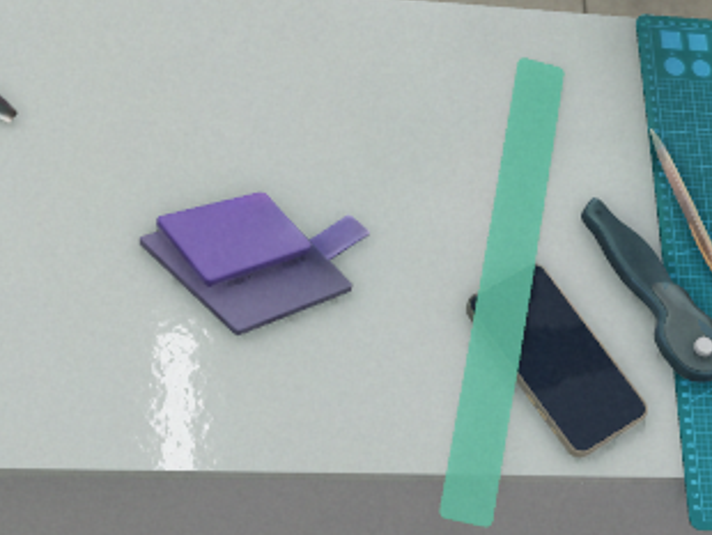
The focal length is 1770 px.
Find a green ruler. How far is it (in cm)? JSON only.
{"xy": [476, 396], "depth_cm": 128.7}
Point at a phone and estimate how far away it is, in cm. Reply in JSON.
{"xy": [554, 336], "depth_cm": 132.2}
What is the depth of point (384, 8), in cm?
140.2
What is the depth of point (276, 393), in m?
1.26
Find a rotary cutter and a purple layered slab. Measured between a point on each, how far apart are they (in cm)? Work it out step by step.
Rotary cutter: pixel (678, 327), depth ≈ 133.7 cm
Purple layered slab: pixel (249, 258), depth ≈ 127.0 cm
Offset across the image ≈ 31.7 cm
Depth offset = 133.7 - 127.0 = 6.7 cm
Distance = √(offset across the image² + depth offset²) = √(31.7² + 6.7²) = 32.4 cm
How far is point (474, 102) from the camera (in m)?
1.39
